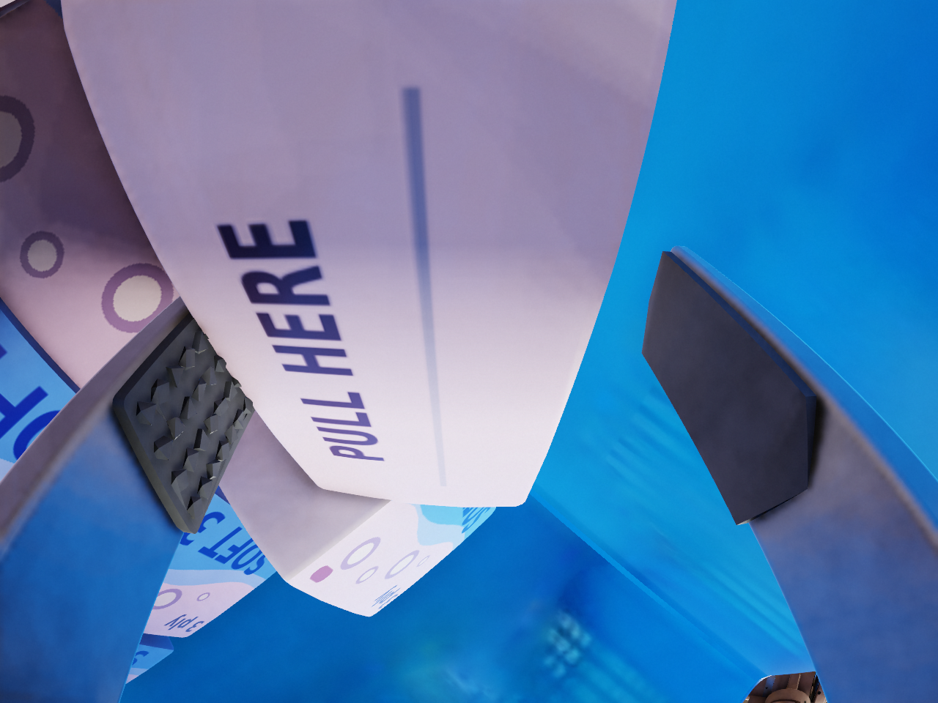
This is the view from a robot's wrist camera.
> Camera view: the spot at pixel (266, 646) left or right of the gripper?
left
> how far the spot at pixel (651, 646) from gripper fingers
[cm]
around 26.8 cm
> Along the tool's pointing axis, how far past the tip is the spot at pixel (728, 616)? [cm]
around 0.7 cm
> Measure the sideways offset of the spot at pixel (728, 616) from the jaws. [cm]
15.0 cm right
